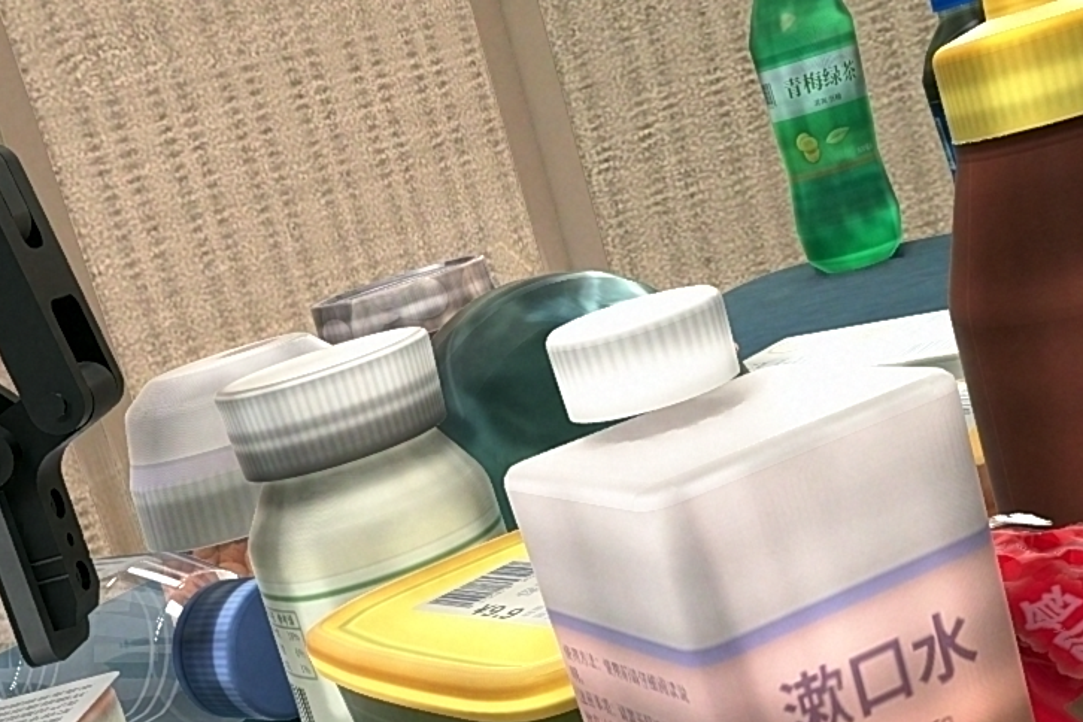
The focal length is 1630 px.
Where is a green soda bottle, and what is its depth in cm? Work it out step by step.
Location: (819, 166)
Opposite edges: (777, 141), (872, 118)
Size in pixels = sqrt((872 - 777)**2 + (141 - 118)**2) = 98 px
Actual size ~ 5.6 cm
Depth = focal length * actual size / size in pixels = 1630 * 5.6 / 98 = 93.1 cm
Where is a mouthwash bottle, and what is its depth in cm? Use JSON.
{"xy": [752, 528], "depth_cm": 22.3}
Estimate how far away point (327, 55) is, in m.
1.518
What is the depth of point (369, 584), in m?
0.368
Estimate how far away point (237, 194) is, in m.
1.469
